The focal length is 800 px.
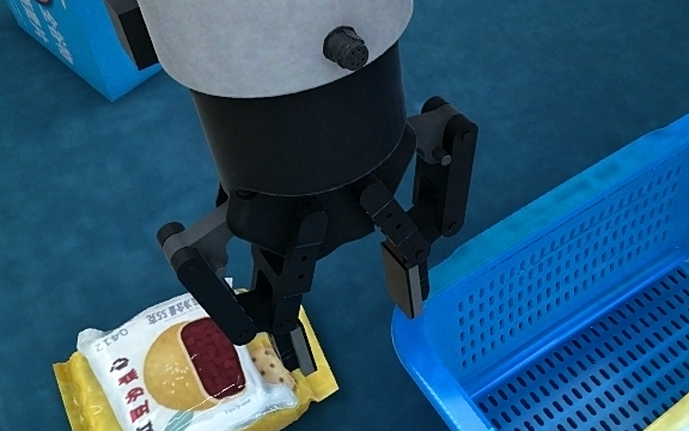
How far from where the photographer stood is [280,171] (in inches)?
10.57

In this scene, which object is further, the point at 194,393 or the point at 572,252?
the point at 572,252

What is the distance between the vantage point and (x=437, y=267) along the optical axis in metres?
0.43

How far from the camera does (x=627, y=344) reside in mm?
514

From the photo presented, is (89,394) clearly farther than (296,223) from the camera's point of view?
Yes

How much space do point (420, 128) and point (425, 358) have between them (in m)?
0.13

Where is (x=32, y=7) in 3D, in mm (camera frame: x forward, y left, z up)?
(626, 249, 166)

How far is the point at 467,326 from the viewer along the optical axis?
463 millimetres

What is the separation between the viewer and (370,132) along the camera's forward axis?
0.27 meters

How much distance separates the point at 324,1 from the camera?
0.22 m

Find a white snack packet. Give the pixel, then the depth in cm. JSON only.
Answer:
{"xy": [163, 362], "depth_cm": 43.9}

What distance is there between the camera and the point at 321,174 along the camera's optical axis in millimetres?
269

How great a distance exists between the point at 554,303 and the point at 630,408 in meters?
0.07

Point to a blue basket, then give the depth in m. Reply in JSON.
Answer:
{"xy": [669, 161], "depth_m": 0.478}

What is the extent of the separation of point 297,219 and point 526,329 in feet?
0.83

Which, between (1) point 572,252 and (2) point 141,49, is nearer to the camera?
(2) point 141,49

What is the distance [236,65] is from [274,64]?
0.01m

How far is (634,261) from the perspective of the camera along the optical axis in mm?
535

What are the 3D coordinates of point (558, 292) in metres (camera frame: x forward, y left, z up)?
(0.504, -0.132, -0.048)
